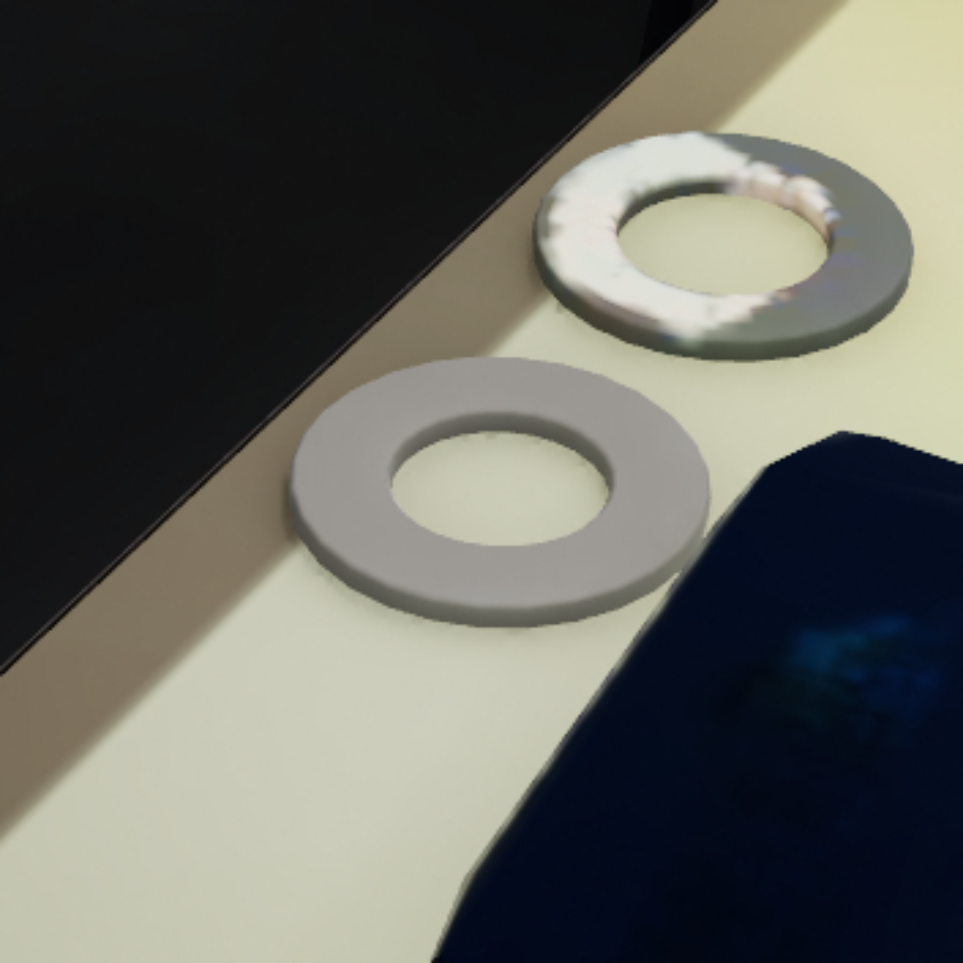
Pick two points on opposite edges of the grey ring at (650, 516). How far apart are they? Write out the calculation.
Physical size ≈ 5.8 cm
Opposite edges: (289, 492), (711, 492)
Apparent size = 711 − 289 = 422 px
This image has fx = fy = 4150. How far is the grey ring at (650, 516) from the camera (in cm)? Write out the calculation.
Depth = focal length × physical size ÷ apparent size = 4150 × 5.8 ÷ 422 = 57.0 cm
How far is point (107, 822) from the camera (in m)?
0.52
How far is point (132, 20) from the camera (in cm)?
212.4
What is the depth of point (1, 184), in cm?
200.0
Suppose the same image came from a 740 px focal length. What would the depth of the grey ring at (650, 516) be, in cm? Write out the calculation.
Depth = focal length × physical size ÷ apparent size = 740 × 5.8 ÷ 422 = 10.2 cm
